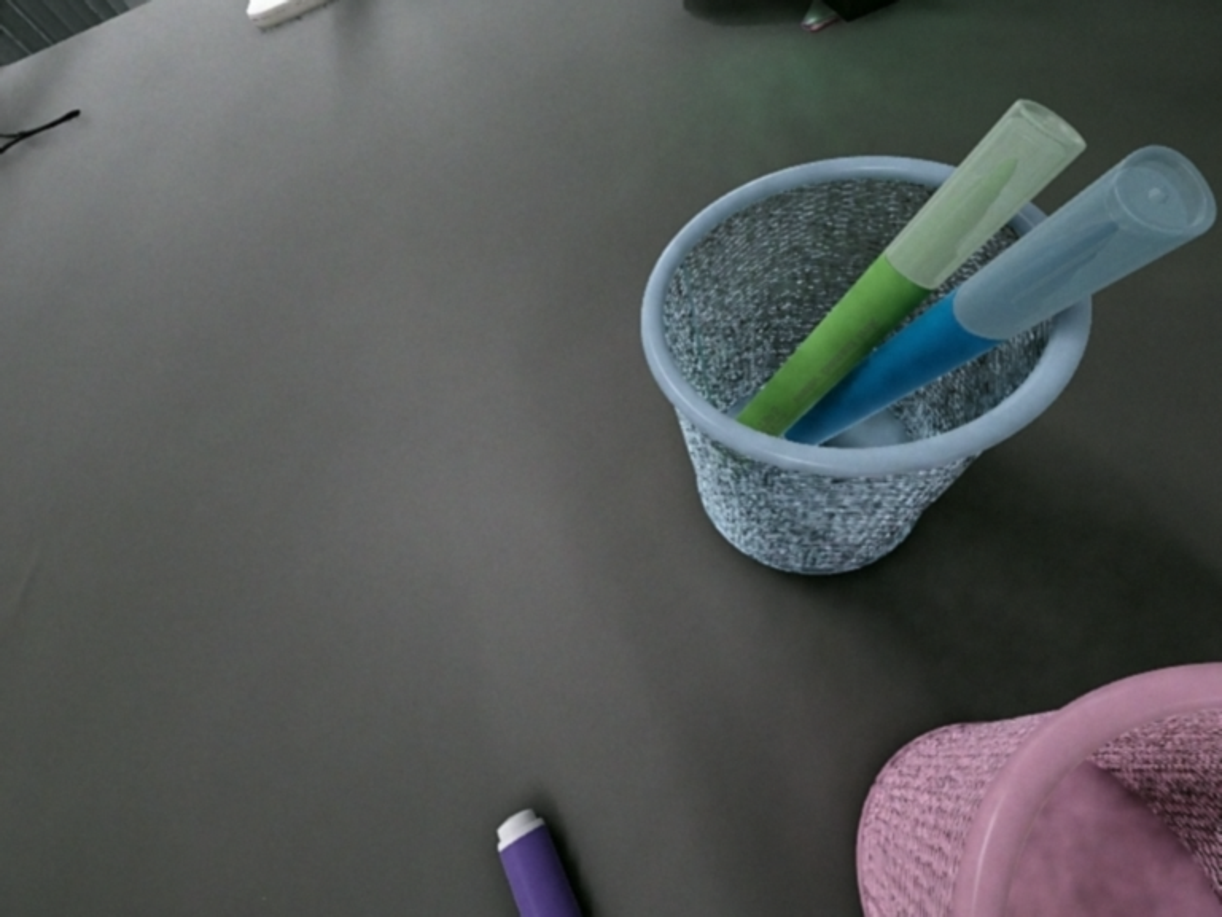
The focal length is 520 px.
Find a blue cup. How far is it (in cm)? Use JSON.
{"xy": [809, 492], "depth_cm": 11.6}
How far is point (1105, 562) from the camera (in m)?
0.165
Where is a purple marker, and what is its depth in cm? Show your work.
Position in the image: (532, 893)
Edge pixels: (509, 880), (559, 860)
Apparent size = √((559 − 509)² + (880 − 860)²) = 54 px
Physical size ≈ 1.5 cm
Distance from the camera = focal length × physical size ÷ apparent size = 520 × 1.5 ÷ 54 = 14.4 cm
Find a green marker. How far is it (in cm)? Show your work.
Position in the image: (805, 382)
Edge pixels: (813, 332), (851, 370)
Apparent size = √((851 − 813)² + (370 − 332)²) = 54 px
Physical size ≈ 1.5 cm
Distance from the camera = focal length × physical size ÷ apparent size = 520 × 1.5 ÷ 54 = 14.4 cm
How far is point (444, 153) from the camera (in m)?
0.376
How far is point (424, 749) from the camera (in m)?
0.189
